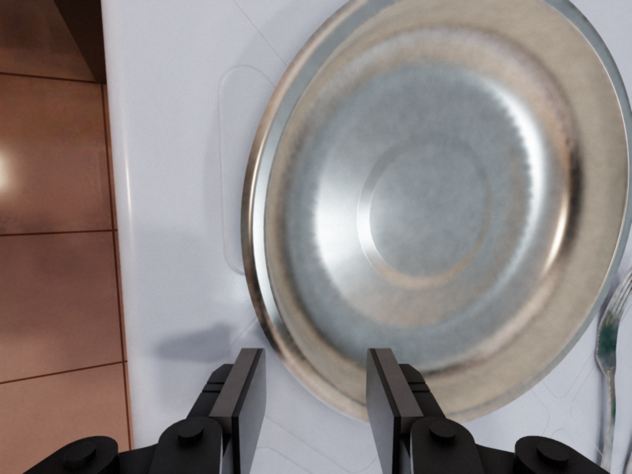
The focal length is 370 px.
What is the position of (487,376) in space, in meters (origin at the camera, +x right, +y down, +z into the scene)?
(0.076, 0.062, 0.165)

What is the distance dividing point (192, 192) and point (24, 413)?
93.7 centimetres

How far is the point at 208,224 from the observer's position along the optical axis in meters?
0.132

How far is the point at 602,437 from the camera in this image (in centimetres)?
25.8

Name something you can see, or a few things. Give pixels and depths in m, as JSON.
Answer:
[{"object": "silver fork", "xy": [608, 360], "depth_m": 0.244}]

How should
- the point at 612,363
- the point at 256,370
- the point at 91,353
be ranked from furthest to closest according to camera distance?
1. the point at 91,353
2. the point at 612,363
3. the point at 256,370

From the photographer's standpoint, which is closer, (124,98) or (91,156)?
(124,98)

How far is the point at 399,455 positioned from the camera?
8.3cm

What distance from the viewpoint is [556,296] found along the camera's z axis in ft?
0.575

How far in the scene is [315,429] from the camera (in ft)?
0.524

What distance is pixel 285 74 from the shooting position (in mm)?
105

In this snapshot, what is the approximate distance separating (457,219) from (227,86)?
11.1cm

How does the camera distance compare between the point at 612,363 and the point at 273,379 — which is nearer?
the point at 273,379

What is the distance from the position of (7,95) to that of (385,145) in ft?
2.757

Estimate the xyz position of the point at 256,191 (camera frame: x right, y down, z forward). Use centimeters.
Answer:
(-1.7, -1.3, 10.7)

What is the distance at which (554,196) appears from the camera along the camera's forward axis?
6.95 inches

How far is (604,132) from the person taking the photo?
155 mm

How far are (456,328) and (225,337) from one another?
10.8 cm
